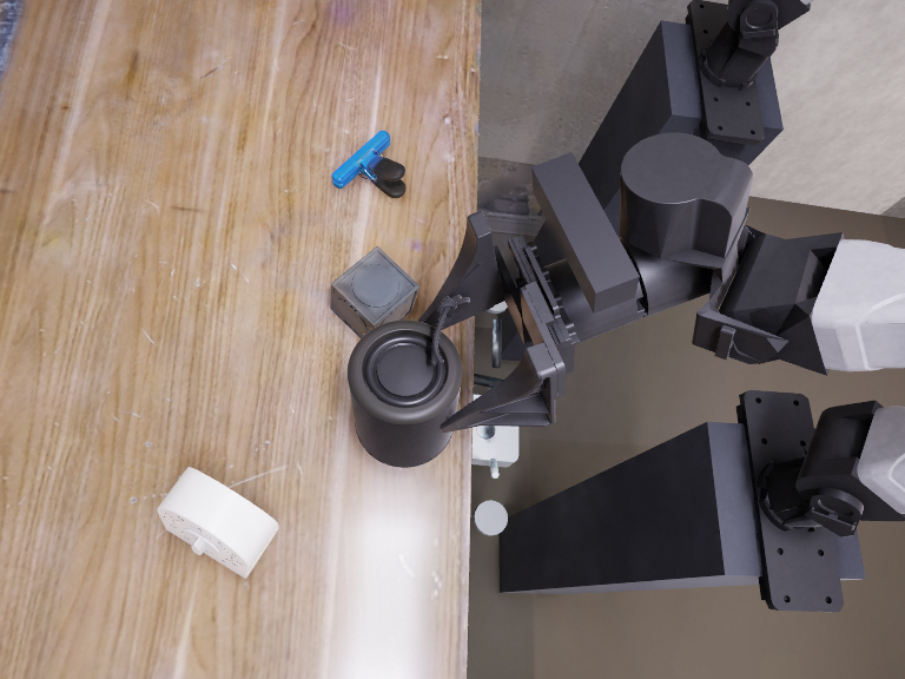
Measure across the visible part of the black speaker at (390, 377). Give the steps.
Actual size ≈ 7.8 cm
Endpoints: (347, 373), (461, 384)
Apparent size = sqrt((461 - 347)^2 + (384 - 373)^2) = 115 px
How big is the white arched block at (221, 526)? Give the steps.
Actual size ≈ 8.0 cm
Endpoints: (169, 492), (262, 553)
Apparent size = sqrt((262 - 169)^2 + (553 - 492)^2) = 111 px
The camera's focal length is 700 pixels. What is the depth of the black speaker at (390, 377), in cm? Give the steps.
Depth = focal length * actual size / apparent size = 700 * 7.8 / 115 = 47.5 cm
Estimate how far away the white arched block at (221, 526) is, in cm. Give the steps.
Depth = focal length * actual size / apparent size = 700 * 8.0 / 111 = 50.5 cm
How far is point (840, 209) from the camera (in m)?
1.93
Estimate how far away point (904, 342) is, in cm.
38.3
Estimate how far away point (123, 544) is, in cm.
54.8
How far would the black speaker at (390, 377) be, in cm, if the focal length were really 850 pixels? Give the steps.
Depth = focal length * actual size / apparent size = 850 * 7.8 / 115 = 57.7 cm
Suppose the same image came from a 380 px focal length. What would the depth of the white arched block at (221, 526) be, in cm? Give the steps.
Depth = focal length * actual size / apparent size = 380 * 8.0 / 111 = 27.4 cm
